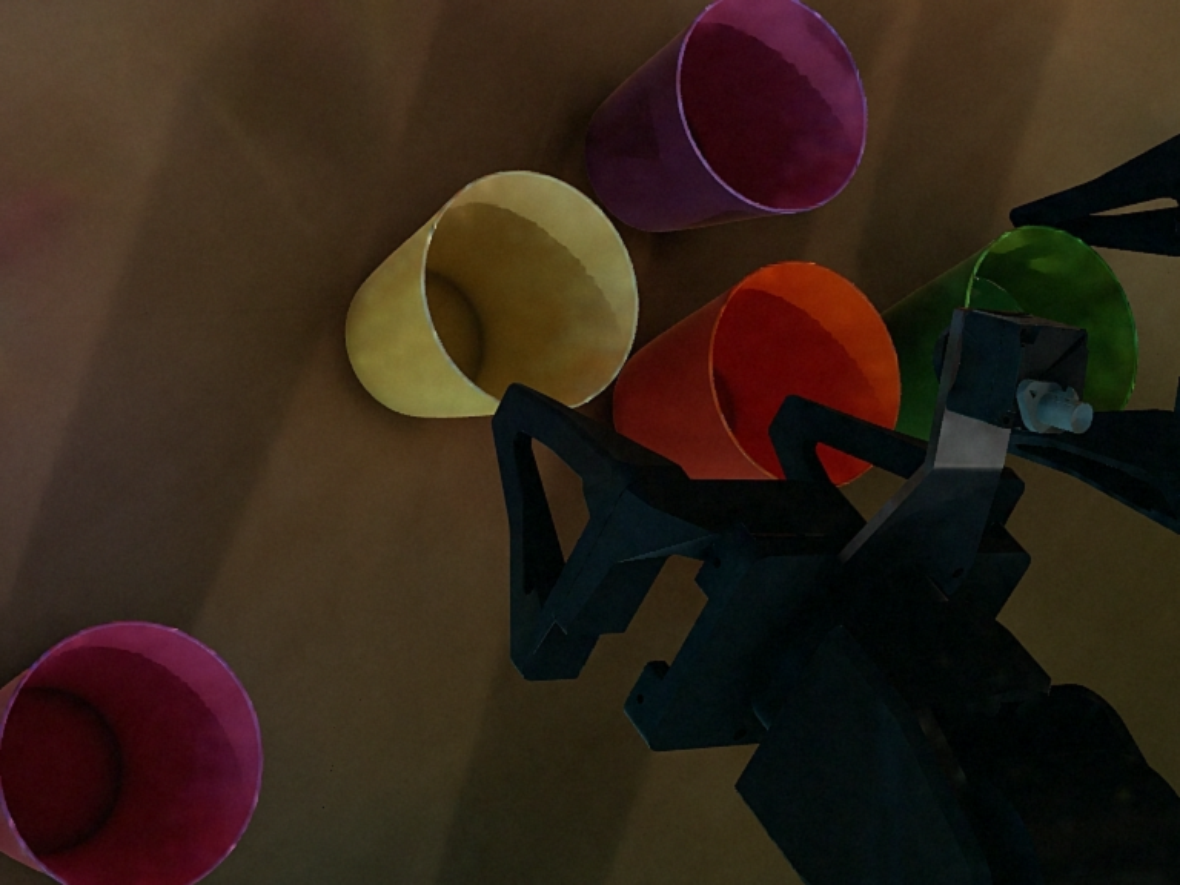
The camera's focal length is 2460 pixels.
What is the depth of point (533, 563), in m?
0.634
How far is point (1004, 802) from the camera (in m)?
0.554
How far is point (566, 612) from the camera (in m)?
0.606
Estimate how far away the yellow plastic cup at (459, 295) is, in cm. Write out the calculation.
Real span ≈ 9.5 cm
Edges: (350, 305), (635, 281)
Apparent span = √((635 − 350)² + (305 − 281)²) = 286 px
Depth = focal length × real span / apparent span = 2460 × 9.5 / 286 = 81.7 cm
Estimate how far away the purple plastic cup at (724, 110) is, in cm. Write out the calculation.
Real span ≈ 9.9 cm
Edges: (585, 132), (863, 90)
Apparent span = √((863 − 585)² + (132 − 90)²) = 281 px
Depth = focal length × real span / apparent span = 2460 × 9.9 / 281 = 86.7 cm
